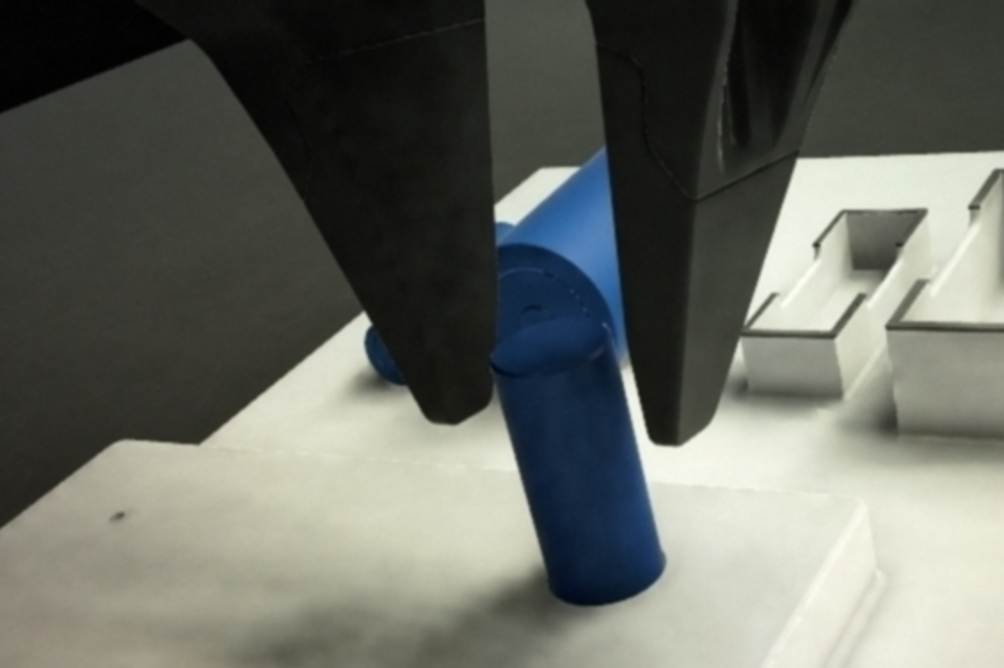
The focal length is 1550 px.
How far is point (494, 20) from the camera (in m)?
0.61
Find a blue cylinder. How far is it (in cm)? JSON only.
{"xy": [539, 372], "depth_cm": 19.4}
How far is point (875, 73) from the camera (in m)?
0.45
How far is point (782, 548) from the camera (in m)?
0.21
